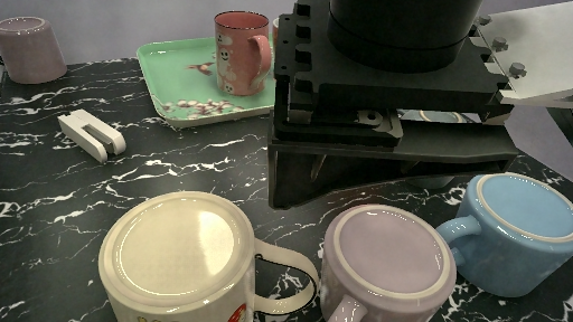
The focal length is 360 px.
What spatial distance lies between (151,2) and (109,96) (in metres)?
0.26

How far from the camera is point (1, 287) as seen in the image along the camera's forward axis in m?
0.33

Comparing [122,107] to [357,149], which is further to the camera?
[122,107]

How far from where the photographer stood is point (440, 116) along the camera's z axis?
0.46m

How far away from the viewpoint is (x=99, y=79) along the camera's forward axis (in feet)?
2.11

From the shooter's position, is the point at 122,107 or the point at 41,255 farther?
the point at 122,107

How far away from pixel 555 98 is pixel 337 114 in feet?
0.27

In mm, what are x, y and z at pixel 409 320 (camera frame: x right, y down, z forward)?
(86, 112, 257)

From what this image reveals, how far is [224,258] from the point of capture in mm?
242

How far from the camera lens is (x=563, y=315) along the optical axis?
0.35 m

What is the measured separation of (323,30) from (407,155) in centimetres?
6.5

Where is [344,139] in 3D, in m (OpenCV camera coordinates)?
(0.022, -0.008, 0.140)

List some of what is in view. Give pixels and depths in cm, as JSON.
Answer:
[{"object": "cream mug", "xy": [172, 236], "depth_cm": 25.5}, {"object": "white stapler", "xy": [90, 134], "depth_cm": 48.9}, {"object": "pink patterned mug", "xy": [252, 43], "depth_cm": 56.1}, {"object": "mauve mug", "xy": [395, 277], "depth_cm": 26.9}]

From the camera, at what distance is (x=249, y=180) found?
1.526 feet

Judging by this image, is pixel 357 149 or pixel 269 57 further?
pixel 269 57

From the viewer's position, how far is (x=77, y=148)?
491mm

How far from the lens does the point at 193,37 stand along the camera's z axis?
0.81 meters

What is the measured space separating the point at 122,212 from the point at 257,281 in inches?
6.91
